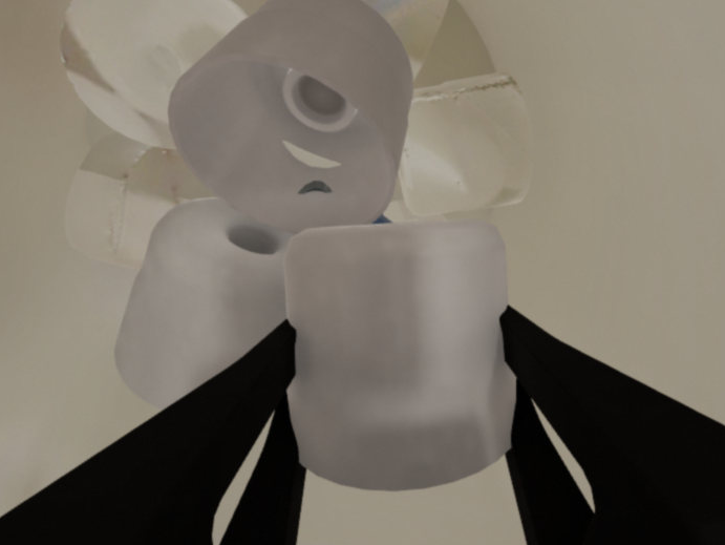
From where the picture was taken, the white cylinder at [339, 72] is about 0.086 m away.
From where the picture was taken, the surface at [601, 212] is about 0.135 m away.
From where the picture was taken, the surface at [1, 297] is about 0.152 m away.
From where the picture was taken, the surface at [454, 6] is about 0.169 m away.
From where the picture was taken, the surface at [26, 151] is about 0.160 m away.
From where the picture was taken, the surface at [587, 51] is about 0.109 m away.
